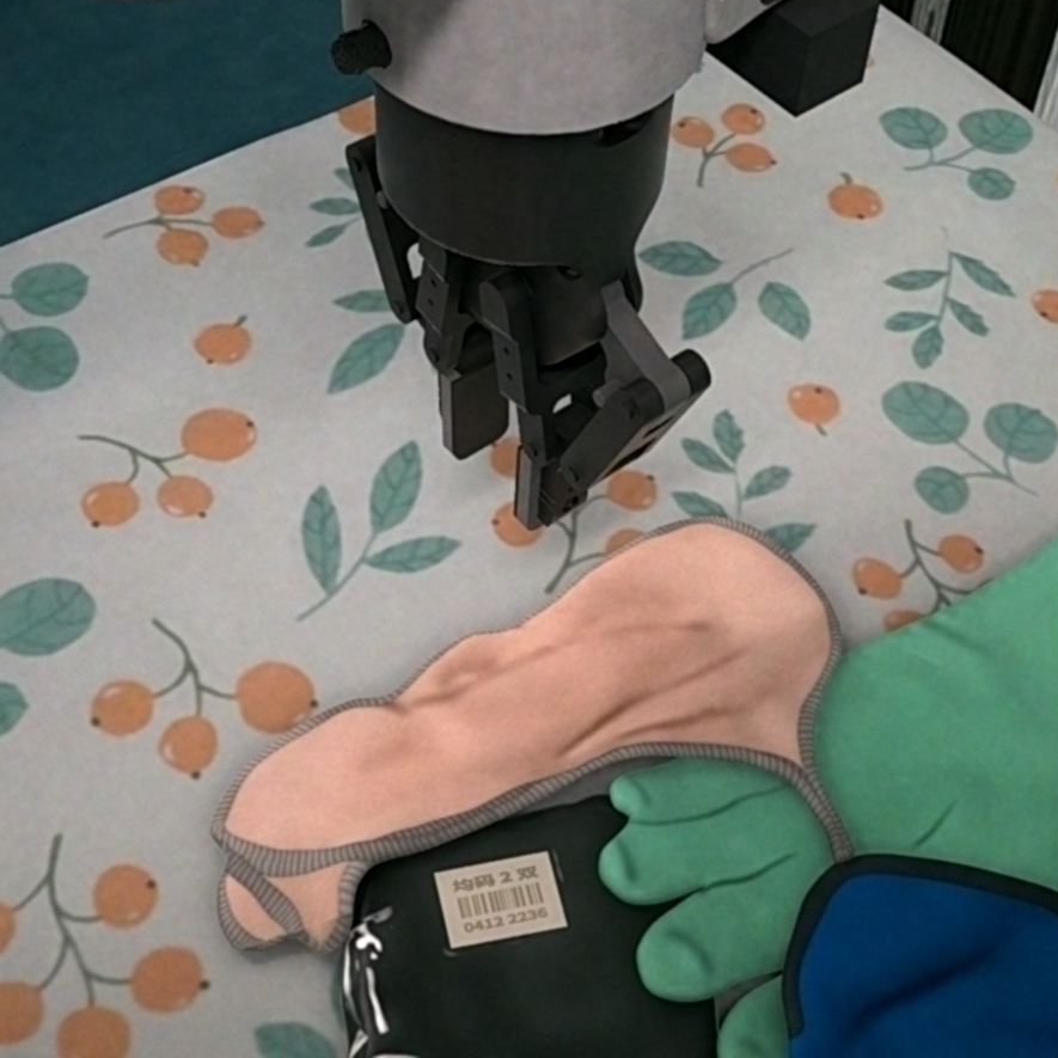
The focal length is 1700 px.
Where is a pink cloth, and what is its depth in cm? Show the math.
Pixel: (719, 576)
Edges: (229, 785), (829, 679)
Apparent size = sqrt((829 - 229)**2 + (785 - 679)**2) = 609 px
Real size ~ 19.8 cm
Distance = focal length * real size / apparent size = 1700 * 19.8 / 609 = 55.3 cm
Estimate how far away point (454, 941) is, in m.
0.503
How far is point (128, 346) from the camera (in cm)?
67.1
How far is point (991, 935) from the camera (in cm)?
51.0
